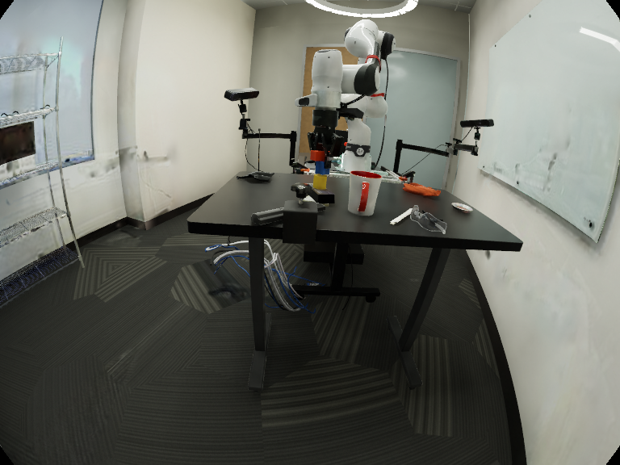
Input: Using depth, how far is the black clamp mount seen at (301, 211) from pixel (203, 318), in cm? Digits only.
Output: 117.5
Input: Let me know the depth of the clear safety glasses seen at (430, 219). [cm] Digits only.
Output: 63.8
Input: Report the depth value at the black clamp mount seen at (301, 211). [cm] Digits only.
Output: 56.7
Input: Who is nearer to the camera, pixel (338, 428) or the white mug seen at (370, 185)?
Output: white mug seen at (370, 185)
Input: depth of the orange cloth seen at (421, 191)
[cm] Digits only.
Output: 97.0
